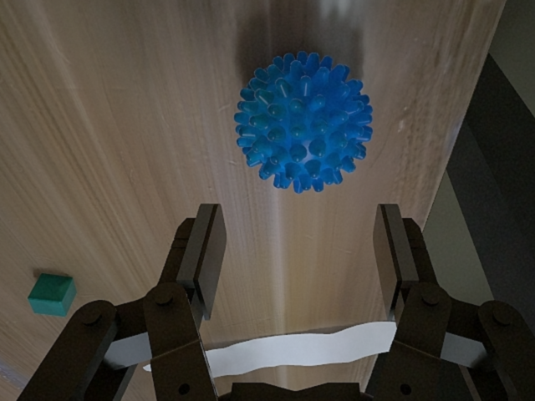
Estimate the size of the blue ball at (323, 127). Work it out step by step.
Physical span: about 6.3 cm
Edges: (237, 105), (370, 139)
Span in the image = sqrt((370 - 237)^2 + (139 - 105)^2) = 137 px
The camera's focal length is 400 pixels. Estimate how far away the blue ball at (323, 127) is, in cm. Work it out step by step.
Depth = focal length * physical span / span in the image = 400 * 6.3 / 137 = 18.4 cm
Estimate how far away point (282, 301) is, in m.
0.379
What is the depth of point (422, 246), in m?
0.134
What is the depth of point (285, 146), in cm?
17.2
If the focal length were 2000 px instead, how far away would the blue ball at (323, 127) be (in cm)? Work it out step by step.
Depth = focal length * physical span / span in the image = 2000 * 6.3 / 137 = 92.0 cm
